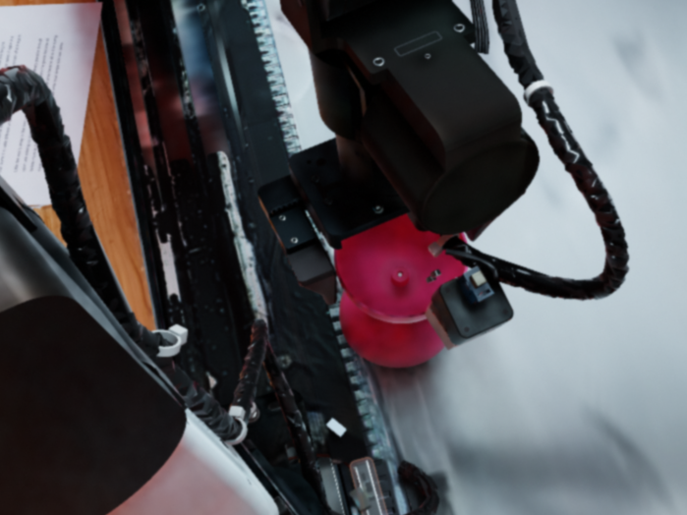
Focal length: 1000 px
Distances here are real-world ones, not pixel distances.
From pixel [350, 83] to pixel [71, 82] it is 44 cm.
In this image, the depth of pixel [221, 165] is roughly 79 cm.
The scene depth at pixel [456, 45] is 44 cm.
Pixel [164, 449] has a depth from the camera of 30 cm.
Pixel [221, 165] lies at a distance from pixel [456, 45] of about 39 cm.
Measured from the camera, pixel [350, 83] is 47 cm away.
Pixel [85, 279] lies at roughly 30 cm from the camera.
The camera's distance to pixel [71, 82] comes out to 84 cm.
